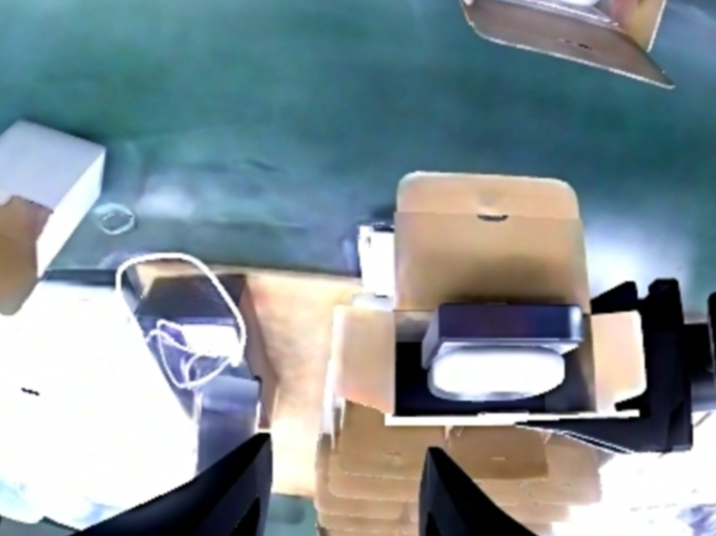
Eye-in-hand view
The white rounded case near x=455, y=374: nearer than 3 in to the end effector's fingertips?
=> no
Which way is the closed white box near x=70, y=378, left or right of the gripper jaws?
=> Pretty sure it's left.
remaining end effector advance to the closed white box near x=70, y=378? (Unit: inches)
=> Close to 10.8 in.
Advance the TCP 30 in along its approach direction: would it remain short of the spot at pixel x=138, y=40?
=> no
I need to line up with the spot at pixel x=138, y=40. How far sideways? (Unit: inches)
=> Something like 7.5 in to the left.
